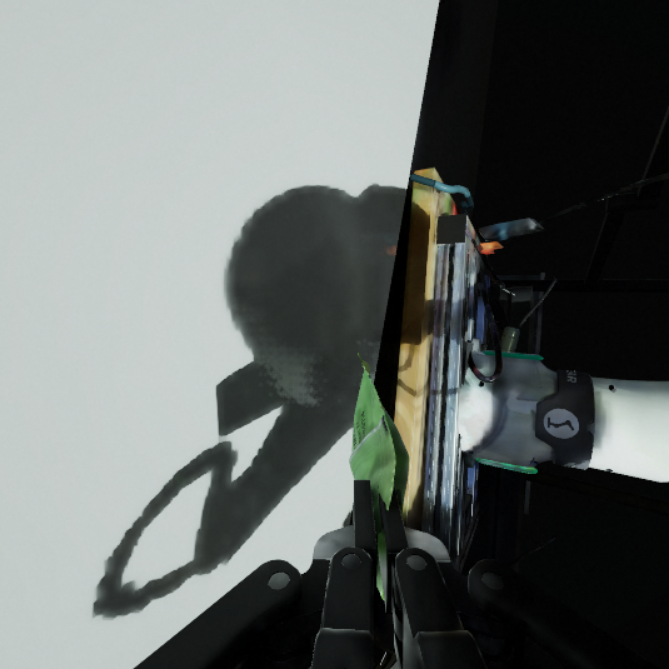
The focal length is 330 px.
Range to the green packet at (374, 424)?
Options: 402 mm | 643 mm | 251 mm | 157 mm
157 mm
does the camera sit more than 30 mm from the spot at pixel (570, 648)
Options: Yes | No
Yes
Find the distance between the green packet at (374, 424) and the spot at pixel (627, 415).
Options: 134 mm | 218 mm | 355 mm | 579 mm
355 mm
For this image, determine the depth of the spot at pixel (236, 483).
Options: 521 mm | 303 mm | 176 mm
176 mm
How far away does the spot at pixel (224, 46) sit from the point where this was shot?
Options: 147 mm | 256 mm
147 mm
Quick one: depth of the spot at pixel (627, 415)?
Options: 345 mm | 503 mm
345 mm
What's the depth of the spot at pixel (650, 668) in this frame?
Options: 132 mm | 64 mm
64 mm
